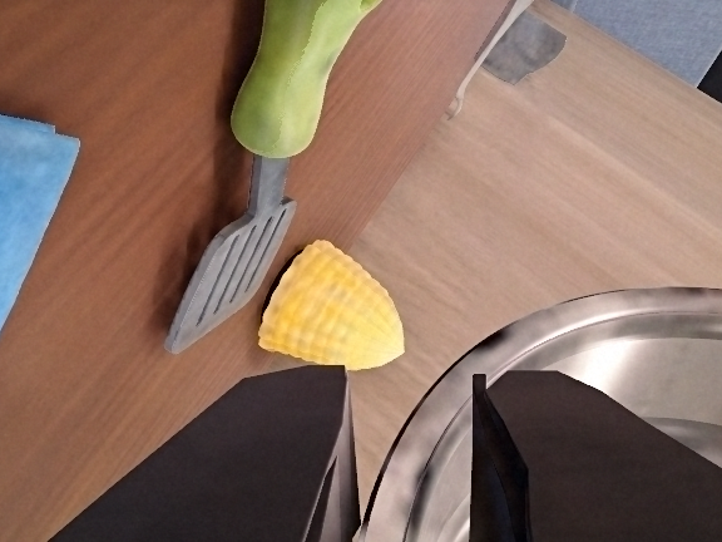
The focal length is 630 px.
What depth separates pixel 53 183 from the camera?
0.264 feet

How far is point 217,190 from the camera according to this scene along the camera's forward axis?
0.427 feet

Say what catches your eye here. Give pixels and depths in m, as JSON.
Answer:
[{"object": "green handled spatula", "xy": [308, 34], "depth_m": 0.105}]

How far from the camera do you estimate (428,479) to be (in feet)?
0.23

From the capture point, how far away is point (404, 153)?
0.24 m

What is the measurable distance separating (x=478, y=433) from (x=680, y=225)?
22.3 centimetres

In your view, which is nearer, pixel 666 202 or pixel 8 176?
pixel 8 176

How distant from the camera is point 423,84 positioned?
0.23 m

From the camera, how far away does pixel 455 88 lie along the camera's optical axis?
271 mm

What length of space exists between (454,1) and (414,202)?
0.08 meters

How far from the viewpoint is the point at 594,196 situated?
0.25 metres

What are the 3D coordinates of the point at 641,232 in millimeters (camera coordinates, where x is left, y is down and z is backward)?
(-112, -15, -245)

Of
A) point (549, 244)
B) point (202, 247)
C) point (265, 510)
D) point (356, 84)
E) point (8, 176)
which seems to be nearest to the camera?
point (265, 510)

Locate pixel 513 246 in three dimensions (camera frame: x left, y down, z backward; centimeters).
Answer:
(-6.0, -1.0, -24.2)

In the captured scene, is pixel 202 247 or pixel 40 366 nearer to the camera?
pixel 40 366

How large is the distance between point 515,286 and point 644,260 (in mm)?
54

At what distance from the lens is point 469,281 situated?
234mm
